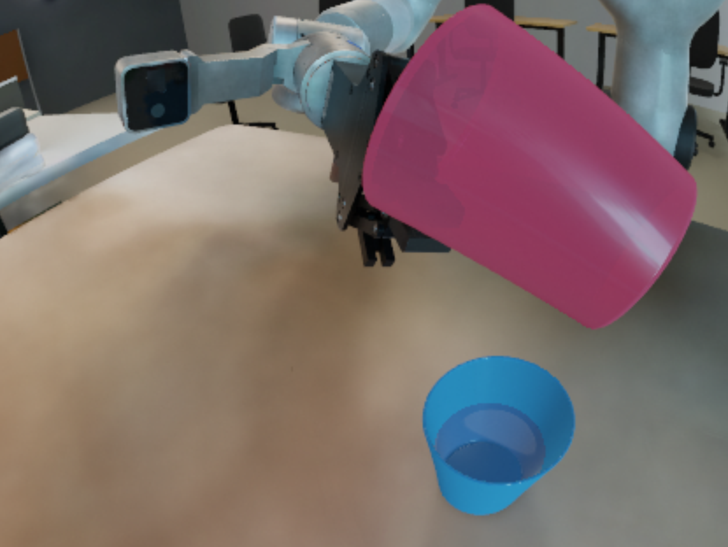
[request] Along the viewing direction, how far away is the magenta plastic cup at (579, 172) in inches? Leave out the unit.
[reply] 3.3
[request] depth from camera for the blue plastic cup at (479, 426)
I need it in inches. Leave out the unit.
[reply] 8.9
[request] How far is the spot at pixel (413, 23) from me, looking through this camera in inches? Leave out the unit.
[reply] 20.3
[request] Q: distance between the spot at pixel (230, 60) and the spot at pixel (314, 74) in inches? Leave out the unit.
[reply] 2.1
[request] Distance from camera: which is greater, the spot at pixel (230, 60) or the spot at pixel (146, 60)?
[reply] spot at pixel (230, 60)
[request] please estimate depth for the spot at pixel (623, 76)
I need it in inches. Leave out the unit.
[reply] 16.7
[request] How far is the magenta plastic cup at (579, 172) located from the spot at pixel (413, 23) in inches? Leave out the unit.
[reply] 21.7
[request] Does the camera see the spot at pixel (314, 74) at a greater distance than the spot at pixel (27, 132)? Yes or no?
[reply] no
